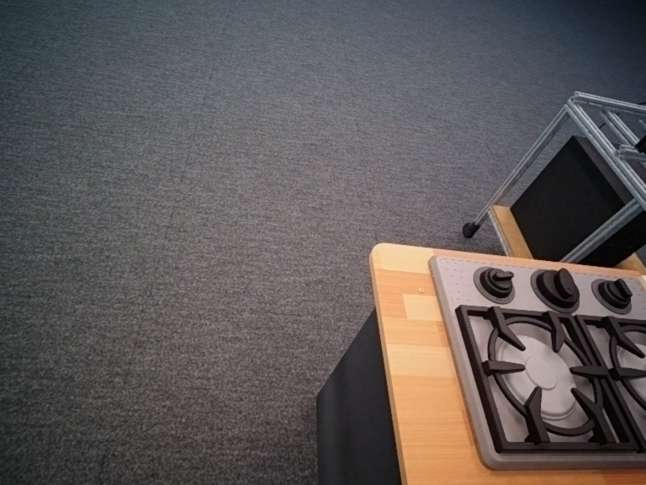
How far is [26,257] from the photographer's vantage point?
88.9 centimetres

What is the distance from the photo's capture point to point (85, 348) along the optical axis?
793mm

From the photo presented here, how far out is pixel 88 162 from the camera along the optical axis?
43.68 inches

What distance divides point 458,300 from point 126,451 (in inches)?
26.30

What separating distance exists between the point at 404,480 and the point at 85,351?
74.4cm

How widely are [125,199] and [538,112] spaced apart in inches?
79.73

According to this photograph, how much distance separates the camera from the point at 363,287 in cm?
104.9

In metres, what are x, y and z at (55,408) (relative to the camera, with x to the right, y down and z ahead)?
(-0.504, 0.312, 0.715)

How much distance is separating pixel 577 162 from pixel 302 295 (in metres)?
0.74

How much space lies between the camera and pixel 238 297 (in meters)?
0.94

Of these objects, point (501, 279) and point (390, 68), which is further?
point (390, 68)

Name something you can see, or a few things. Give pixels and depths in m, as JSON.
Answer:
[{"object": "knob", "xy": [563, 294], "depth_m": 0.415}]

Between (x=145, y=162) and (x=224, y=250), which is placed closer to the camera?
(x=224, y=250)

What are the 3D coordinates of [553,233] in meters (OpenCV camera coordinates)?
(0.581, -0.022, 0.957)

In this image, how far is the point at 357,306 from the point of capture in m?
1.01

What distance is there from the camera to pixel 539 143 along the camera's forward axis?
3.183 feet

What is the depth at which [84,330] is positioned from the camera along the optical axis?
81.5 centimetres

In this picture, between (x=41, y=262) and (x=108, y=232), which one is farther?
(x=108, y=232)
